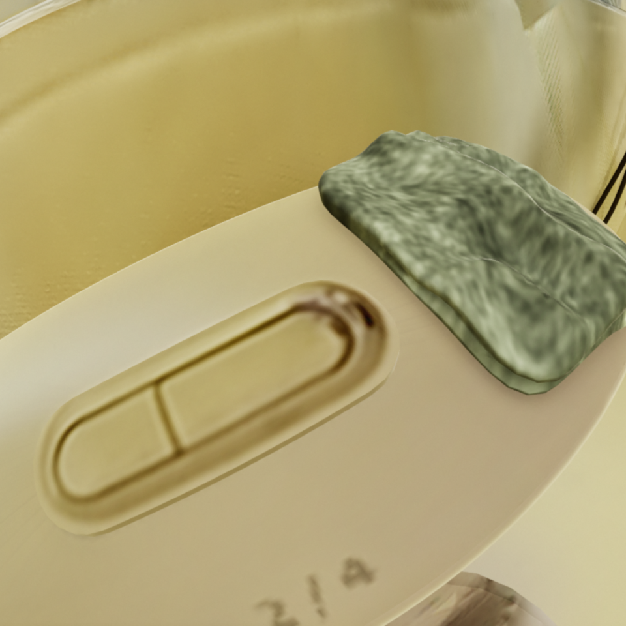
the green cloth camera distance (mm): 109
